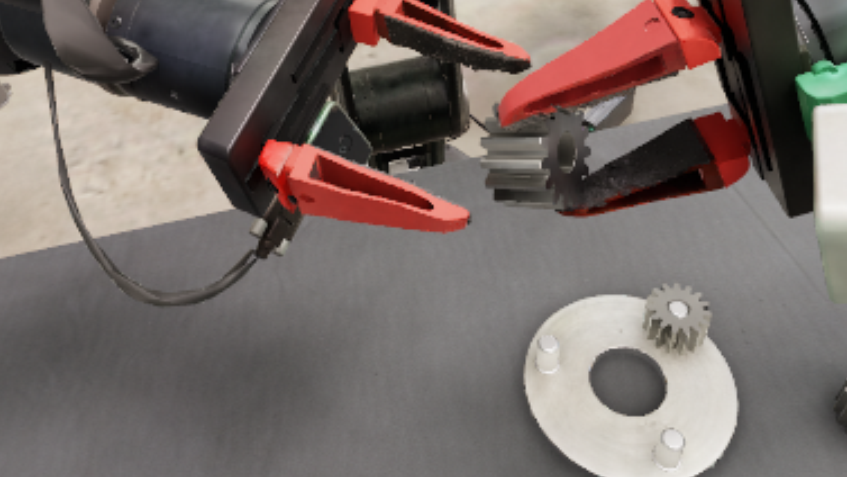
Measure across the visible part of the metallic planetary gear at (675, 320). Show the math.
Physical span ≈ 4.4 cm
Endpoints: (667, 353), (683, 290)
Span in pixels = sqrt((683 - 667)^2 + (353 - 290)^2) = 65 px
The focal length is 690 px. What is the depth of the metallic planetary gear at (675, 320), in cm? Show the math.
Distance from the camera = focal length * physical span / span in pixels = 690 * 4.4 / 65 = 46.7 cm
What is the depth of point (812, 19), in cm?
20.7
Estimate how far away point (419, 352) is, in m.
0.50
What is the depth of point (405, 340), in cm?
51.0
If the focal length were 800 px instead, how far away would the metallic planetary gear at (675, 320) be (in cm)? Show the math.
Distance from the camera = focal length * physical span / span in pixels = 800 * 4.4 / 65 = 54.2 cm
